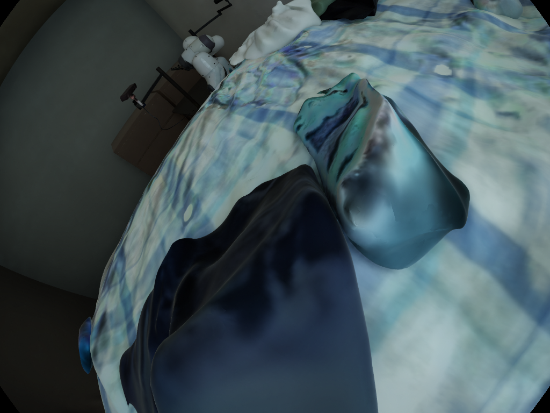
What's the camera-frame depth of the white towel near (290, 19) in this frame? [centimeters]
55.6cm
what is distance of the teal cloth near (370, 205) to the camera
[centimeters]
14.9cm
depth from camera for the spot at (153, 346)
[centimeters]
23.7cm
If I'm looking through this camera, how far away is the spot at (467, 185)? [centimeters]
18.5cm
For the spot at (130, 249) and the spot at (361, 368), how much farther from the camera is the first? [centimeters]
43.7cm
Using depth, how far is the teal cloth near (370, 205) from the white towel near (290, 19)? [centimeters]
72.8cm
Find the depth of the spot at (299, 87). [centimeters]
47.3cm
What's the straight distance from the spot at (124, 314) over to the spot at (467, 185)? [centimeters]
70.5cm
